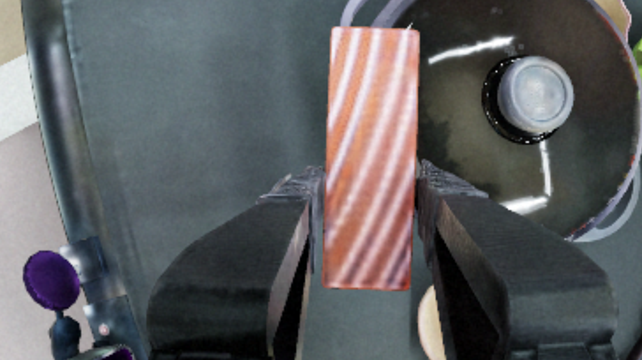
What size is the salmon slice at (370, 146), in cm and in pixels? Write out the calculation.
Real size ≈ 7.5 cm
Opposite edges: (366, 289), (375, 28)
Apparent size = √((375 - 366)² + (289 - 28)²) = 261 px
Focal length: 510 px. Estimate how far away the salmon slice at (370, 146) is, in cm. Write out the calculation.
Distance = focal length × real size / apparent size = 510 × 7.5 / 261 = 14.7 cm
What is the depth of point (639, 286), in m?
0.26
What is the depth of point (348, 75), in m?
0.14
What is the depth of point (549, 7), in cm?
17.6
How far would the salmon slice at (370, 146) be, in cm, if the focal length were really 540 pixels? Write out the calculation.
Distance = focal length × real size / apparent size = 540 × 7.5 / 261 = 15.5 cm
